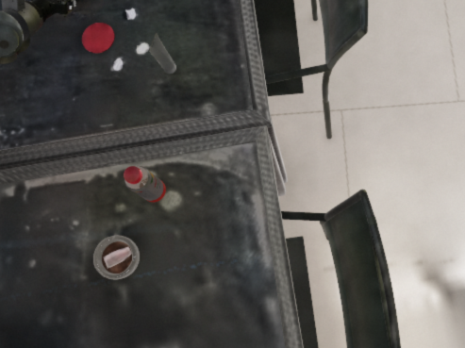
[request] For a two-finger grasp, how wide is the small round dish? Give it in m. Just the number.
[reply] 0.11
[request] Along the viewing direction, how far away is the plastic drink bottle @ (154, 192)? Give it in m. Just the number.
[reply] 1.36
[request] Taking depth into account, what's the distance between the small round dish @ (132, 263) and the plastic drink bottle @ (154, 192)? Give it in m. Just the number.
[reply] 0.18
